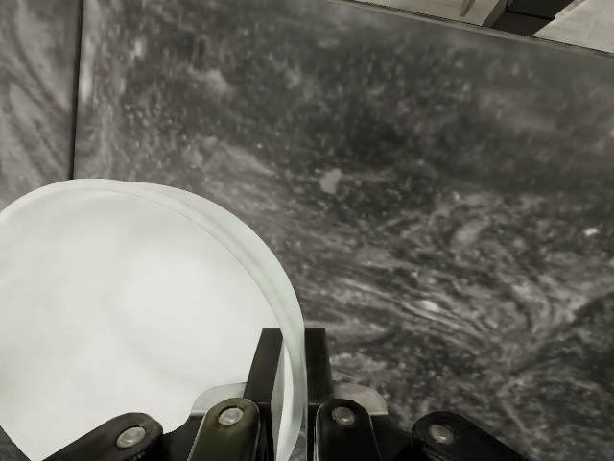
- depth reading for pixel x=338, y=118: 247 millimetres
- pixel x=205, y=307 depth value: 168 millimetres
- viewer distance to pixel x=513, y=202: 237 millimetres
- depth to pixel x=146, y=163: 285 millimetres
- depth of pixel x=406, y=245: 258 millimetres
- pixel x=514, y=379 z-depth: 264 millimetres
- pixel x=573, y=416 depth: 261 millimetres
